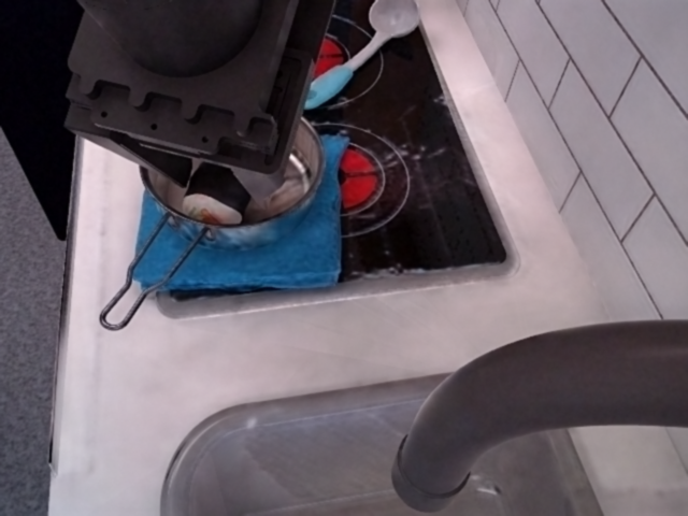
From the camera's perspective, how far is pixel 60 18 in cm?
60.0

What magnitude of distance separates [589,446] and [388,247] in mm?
140

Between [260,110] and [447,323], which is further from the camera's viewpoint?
[447,323]

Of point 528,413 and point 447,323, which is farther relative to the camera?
point 447,323

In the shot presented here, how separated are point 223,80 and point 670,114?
18.8 centimetres

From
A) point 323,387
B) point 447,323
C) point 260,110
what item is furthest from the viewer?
point 447,323

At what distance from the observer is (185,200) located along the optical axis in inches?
12.53

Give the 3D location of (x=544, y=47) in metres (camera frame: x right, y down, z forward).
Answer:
(0.118, -0.123, 0.369)

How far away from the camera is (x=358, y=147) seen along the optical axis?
389mm

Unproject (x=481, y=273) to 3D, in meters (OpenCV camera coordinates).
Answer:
(0.074, 0.008, 0.338)

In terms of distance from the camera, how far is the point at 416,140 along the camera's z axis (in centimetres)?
39.6

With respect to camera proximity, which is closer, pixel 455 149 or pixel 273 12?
pixel 273 12

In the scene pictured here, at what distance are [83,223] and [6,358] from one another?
76.3 centimetres

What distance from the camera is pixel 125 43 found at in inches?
8.09

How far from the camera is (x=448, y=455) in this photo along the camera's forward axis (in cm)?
15.9

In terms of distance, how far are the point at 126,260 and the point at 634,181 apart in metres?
0.26

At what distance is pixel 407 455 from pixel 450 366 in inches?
5.25

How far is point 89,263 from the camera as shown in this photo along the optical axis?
13.08 inches

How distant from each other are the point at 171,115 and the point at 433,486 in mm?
155

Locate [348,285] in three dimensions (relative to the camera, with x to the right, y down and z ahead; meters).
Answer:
(0.003, 0.014, 0.329)

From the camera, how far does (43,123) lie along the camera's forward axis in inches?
27.30

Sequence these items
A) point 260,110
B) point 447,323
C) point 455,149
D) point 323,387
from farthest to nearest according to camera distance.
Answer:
point 455,149 > point 447,323 > point 323,387 > point 260,110

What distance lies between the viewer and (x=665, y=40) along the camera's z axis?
267 millimetres
